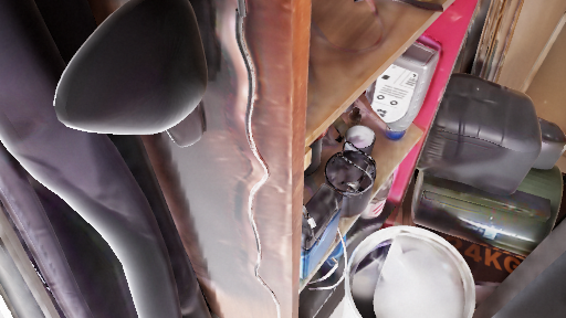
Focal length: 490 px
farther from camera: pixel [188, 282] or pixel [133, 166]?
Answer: pixel [188, 282]
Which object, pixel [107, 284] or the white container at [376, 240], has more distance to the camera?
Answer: white container at [376, 240]
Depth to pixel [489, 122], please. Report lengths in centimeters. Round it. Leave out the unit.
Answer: 110
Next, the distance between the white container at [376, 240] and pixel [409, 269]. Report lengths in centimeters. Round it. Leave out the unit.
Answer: 11
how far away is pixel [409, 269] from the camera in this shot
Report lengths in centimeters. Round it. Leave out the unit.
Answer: 114
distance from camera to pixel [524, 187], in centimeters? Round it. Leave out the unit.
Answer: 119
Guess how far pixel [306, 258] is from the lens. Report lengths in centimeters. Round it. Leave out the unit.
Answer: 81
